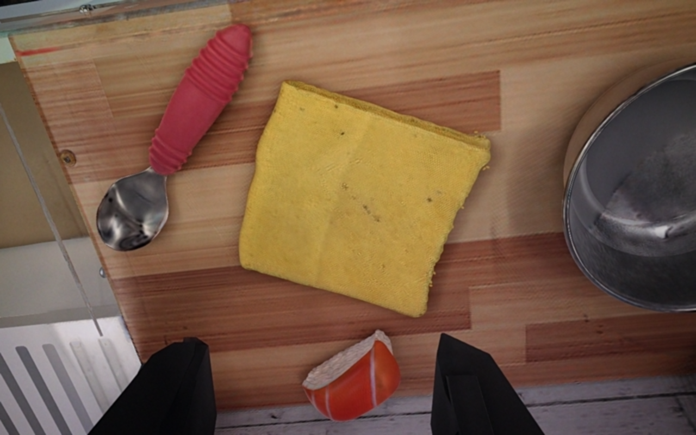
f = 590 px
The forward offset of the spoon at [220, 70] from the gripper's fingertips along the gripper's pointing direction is 15.5 cm.
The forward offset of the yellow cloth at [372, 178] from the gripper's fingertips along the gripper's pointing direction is 15.6 cm.
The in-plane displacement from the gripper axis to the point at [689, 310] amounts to 16.2 cm right and 5.9 cm down.
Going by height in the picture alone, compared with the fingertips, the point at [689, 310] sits higher.
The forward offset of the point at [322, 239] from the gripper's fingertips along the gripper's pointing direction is 16.0 cm.
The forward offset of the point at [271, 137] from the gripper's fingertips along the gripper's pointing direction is 15.6 cm.
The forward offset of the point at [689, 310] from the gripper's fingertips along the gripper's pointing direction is 11.9 cm.
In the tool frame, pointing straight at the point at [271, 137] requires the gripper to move up.
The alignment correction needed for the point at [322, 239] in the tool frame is 0.7 cm left and 4.4 cm down.
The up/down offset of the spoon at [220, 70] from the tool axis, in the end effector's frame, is 4.2 cm up.
